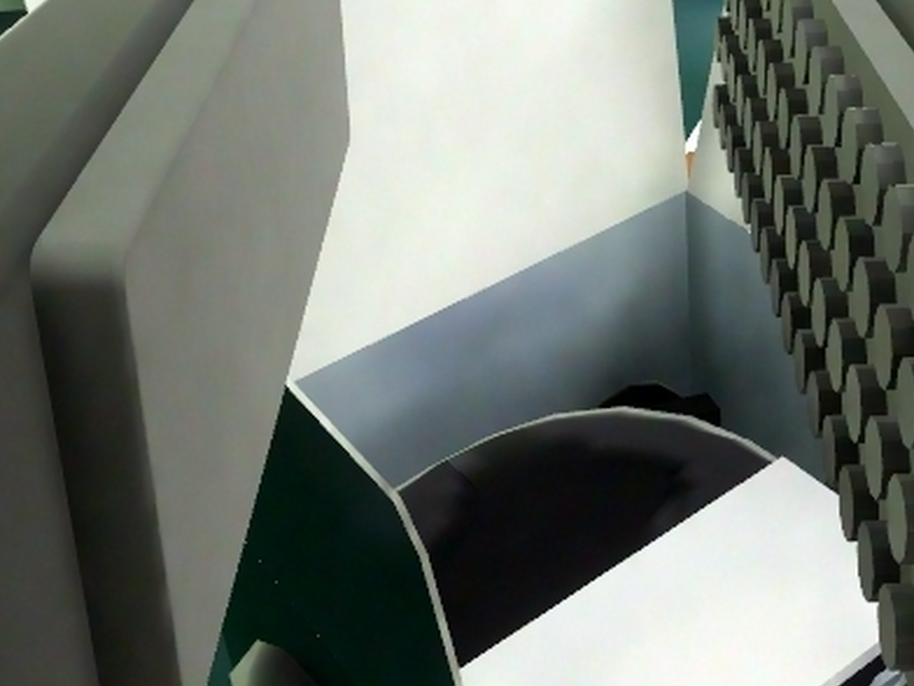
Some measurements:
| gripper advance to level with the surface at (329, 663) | 1.0 cm |
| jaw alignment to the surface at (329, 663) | 1.7 cm left; 6.6 cm down |
